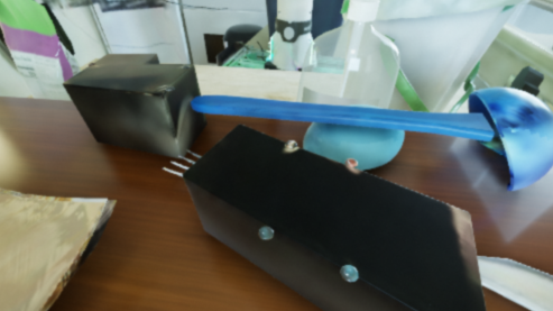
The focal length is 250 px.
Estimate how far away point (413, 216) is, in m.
0.087
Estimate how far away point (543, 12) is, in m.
1.347
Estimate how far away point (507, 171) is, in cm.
16.8
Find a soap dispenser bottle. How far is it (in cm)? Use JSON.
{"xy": [341, 71], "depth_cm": 27.3}
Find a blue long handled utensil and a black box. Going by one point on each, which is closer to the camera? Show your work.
Blue long handled utensil: at (527, 147), depth ≈ 12.6 cm
Black box: at (123, 111), depth ≈ 16.4 cm
Comparison: 12.6 < 16.4
Answer: blue long handled utensil
